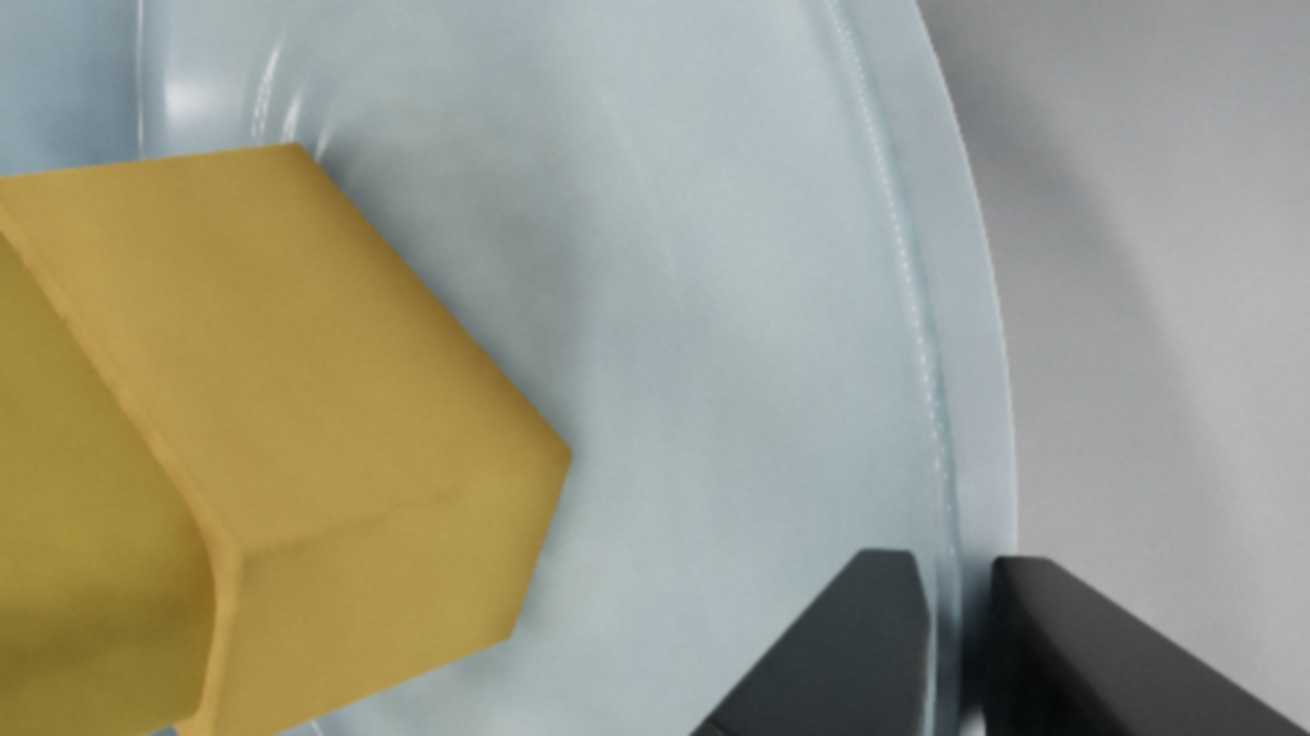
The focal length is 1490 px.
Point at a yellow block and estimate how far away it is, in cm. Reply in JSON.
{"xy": [169, 514], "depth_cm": 13.6}
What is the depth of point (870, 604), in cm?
9.3
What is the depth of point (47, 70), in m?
0.217
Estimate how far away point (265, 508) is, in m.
0.138
